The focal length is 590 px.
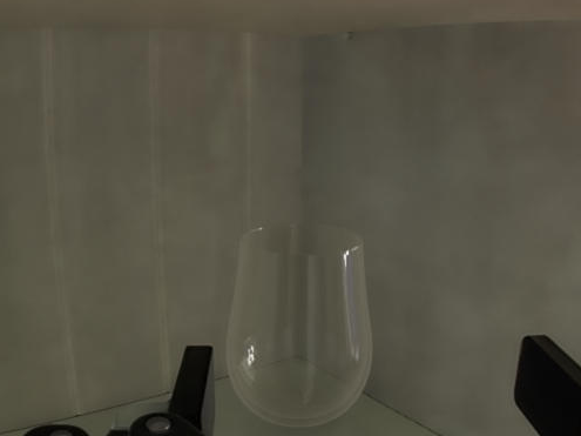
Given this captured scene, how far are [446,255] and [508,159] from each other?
0.067 meters

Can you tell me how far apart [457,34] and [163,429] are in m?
0.255

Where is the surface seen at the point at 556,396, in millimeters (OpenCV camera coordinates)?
(67, 44, 133)

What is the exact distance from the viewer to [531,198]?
26.9 cm

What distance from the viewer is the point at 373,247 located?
364 millimetres

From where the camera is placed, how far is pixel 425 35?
307 mm

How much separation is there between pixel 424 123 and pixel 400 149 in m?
0.024

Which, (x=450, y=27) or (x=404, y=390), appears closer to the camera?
(x=450, y=27)

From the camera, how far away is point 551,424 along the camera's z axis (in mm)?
134

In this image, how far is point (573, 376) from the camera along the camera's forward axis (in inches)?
5.07

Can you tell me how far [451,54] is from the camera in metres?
0.295

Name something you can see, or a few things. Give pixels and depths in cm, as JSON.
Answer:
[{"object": "clear glass", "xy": [296, 276], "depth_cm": 30.9}]

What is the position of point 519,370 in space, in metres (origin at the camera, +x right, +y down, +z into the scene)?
(0.065, 0.043, 0.156)

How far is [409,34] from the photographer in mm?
316

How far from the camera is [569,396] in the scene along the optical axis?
0.417 ft

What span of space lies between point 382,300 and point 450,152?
10.7 centimetres
